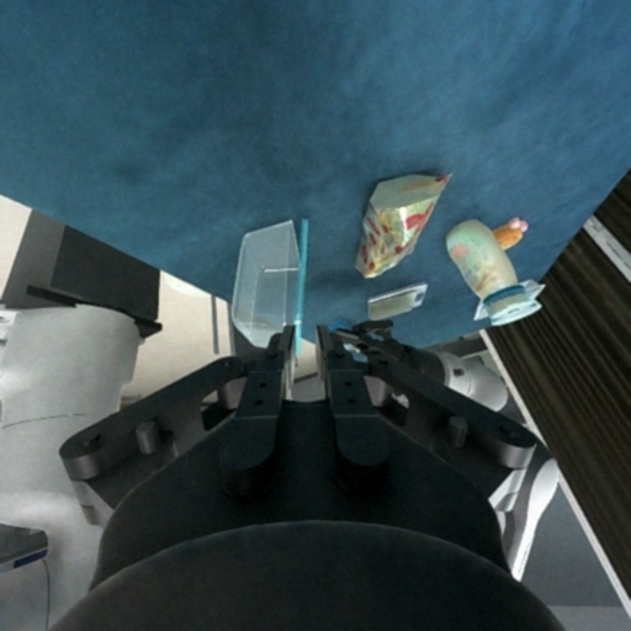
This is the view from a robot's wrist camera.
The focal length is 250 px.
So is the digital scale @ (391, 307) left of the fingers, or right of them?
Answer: Right!
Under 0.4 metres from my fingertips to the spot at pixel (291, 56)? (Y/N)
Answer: Y
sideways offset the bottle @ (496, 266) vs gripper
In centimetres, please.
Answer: My estimate is 24.5 centimetres right.
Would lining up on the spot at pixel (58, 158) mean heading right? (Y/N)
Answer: N
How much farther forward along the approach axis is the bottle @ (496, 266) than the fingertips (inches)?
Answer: About 7.1 inches along the axis.
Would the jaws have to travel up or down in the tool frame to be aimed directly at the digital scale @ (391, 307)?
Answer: Go down.
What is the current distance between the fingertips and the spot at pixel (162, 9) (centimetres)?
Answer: Approximately 20.3 centimetres.
